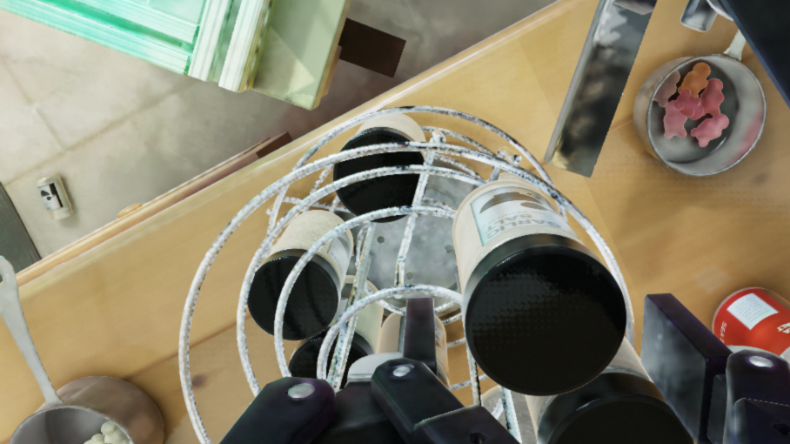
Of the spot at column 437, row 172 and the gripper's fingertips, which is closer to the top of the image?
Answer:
The spot at column 437, row 172.
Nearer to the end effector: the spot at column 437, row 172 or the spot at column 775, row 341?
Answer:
The spot at column 437, row 172.
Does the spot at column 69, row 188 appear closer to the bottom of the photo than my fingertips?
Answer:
No.
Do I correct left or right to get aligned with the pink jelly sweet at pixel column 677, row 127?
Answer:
Right.
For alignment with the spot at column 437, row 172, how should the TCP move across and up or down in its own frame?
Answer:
0.026 m left; 0.027 m up.
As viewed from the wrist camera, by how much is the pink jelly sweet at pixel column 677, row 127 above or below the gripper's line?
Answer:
0.029 m up.
